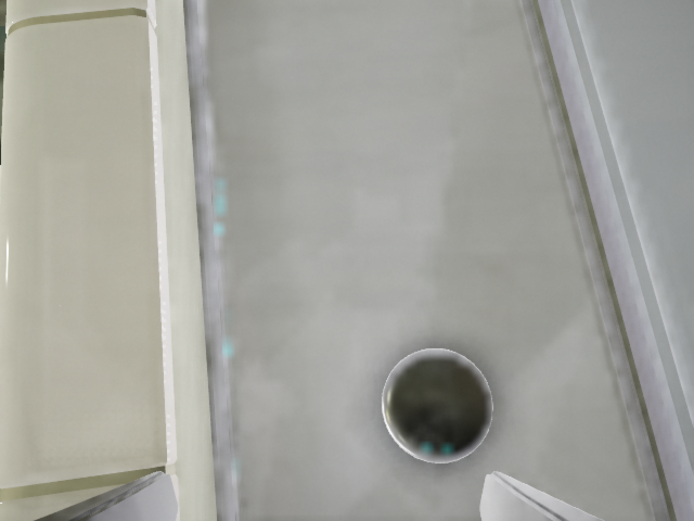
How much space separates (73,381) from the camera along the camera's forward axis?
0.532 ft

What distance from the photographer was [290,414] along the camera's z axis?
0.174 metres

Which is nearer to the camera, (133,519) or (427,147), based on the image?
(133,519)

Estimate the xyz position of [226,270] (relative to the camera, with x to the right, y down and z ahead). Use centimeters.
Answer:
(-4.1, 0.3, 18.7)

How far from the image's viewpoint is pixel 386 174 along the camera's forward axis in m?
0.197

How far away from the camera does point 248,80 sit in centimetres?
20.6

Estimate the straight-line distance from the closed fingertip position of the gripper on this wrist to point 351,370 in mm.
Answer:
67

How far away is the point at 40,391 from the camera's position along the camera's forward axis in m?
0.161

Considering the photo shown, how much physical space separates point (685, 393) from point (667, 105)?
104mm

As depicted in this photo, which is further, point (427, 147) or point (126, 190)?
point (427, 147)

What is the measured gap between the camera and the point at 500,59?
211mm

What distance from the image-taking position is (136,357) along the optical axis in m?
0.164

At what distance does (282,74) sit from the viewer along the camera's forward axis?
20.7 cm

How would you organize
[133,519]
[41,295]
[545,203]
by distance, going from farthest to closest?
[545,203], [41,295], [133,519]

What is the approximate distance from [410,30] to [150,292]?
136 millimetres

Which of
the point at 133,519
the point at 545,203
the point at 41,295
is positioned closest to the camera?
the point at 133,519

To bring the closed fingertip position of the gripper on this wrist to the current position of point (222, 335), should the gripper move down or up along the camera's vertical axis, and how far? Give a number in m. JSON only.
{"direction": "up", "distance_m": 0.021}

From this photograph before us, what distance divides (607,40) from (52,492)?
0.796ft

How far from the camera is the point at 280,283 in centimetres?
18.6

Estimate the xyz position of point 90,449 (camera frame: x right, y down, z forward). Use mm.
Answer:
(-73, 54, 157)

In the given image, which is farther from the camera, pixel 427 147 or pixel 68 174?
pixel 427 147

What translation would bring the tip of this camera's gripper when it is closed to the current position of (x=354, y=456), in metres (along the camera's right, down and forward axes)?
(0.006, 0.014, 0.059)

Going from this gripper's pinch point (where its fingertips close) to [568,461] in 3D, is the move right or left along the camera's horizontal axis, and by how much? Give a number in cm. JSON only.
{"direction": "right", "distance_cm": 7.3}

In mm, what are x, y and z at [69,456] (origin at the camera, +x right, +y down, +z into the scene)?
(-78, 55, 157)

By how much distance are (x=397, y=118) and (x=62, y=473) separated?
6.13 inches

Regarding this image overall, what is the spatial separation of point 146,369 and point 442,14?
0.550 ft

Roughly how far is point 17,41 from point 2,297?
0.301ft
